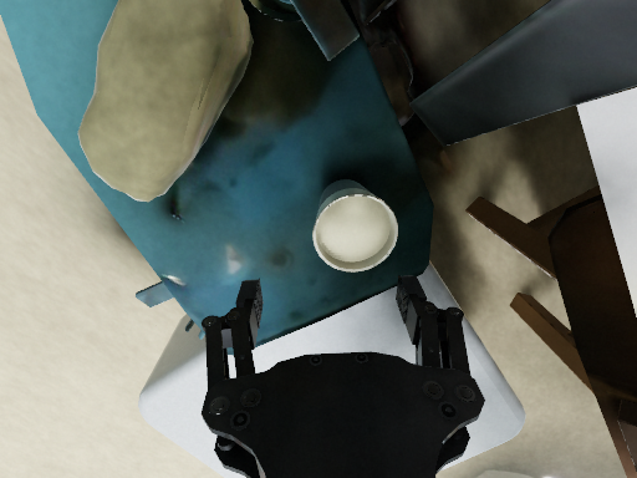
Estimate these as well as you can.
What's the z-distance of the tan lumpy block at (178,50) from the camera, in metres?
0.189 metres.
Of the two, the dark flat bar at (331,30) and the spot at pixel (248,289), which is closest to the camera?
The spot at pixel (248,289).
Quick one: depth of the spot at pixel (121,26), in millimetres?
184 millimetres.
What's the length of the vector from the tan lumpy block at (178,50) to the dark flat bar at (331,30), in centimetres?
9.9 centimetres.
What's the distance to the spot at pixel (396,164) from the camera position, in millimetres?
295 millimetres.
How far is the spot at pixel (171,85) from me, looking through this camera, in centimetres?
19.5 centimetres.
